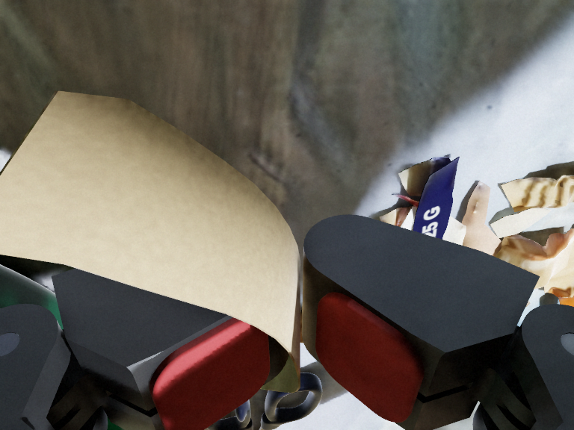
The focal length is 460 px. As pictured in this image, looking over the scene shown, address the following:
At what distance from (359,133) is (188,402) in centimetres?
10.9

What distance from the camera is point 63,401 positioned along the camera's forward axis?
4.02 inches

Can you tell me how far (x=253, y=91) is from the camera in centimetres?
15.6

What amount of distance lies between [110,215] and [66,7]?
9.2 cm

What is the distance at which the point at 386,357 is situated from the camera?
10.6 centimetres

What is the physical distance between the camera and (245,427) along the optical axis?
370 mm

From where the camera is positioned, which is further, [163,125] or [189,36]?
[189,36]

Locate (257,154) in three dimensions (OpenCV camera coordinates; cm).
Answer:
(-1.1, -2.3, 17.5)

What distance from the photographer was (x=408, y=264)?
0.115 metres

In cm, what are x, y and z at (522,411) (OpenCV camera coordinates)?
(5.1, 4.3, 10.1)

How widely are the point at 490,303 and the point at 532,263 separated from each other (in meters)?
0.167

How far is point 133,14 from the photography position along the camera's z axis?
0.127 meters

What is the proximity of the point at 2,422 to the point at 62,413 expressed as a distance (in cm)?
2.1

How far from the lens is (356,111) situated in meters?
0.163

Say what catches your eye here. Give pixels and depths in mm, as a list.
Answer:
- cream card scrap (527,218): 237 mm
- wavy-patterned card strip (549,192): 218 mm
- curved brown cardboard sheet (102,205): 58 mm
- navy printed strip (439,213): 217 mm
- scissors (278,416): 375 mm

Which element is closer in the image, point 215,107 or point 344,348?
point 344,348

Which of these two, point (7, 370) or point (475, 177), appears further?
point (475, 177)

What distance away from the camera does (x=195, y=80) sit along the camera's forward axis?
5.81 inches
